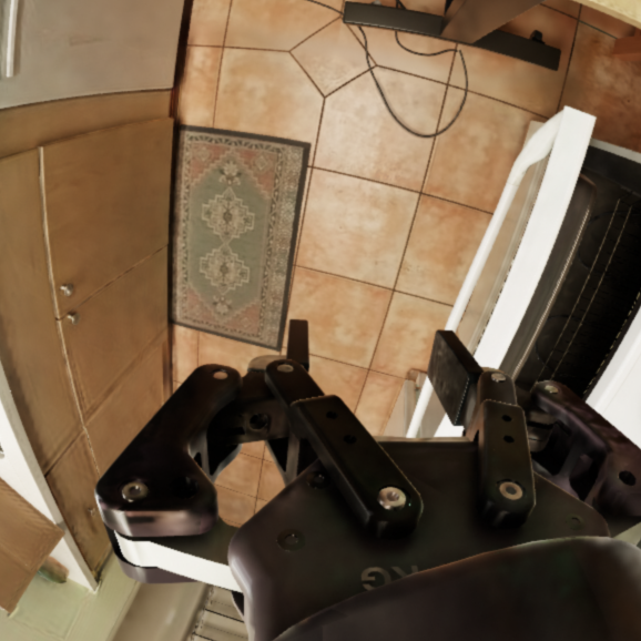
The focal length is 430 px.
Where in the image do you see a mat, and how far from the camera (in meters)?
(255, 194), 1.382 meters

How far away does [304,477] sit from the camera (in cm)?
8.6

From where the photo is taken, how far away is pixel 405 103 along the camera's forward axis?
1.16 meters

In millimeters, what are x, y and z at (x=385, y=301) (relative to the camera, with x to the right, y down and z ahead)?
(229, -68, 1499)

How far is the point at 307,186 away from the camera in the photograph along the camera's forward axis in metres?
1.34

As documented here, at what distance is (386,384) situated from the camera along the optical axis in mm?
1675

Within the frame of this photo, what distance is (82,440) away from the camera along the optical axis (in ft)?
3.77

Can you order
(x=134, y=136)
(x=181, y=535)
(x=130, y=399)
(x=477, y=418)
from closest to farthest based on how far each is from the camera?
(x=181, y=535)
(x=477, y=418)
(x=134, y=136)
(x=130, y=399)

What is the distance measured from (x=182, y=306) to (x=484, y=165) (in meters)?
1.23

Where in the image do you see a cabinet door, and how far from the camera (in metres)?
[113,169], 0.975 metres

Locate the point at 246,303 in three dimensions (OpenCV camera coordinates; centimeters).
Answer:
(-27.8, -6.5, 159.9)

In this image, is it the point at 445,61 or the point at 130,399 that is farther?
the point at 130,399

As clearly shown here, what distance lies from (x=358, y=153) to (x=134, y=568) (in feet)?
4.36

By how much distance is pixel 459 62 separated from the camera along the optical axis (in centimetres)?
106.5

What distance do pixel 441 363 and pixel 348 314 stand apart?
4.571 ft

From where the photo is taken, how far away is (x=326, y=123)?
1232 mm

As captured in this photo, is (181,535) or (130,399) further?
(130,399)

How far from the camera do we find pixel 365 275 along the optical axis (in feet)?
4.81

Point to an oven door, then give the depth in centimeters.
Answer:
(557, 214), 48.6 centimeters

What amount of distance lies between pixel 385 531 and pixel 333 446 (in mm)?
22
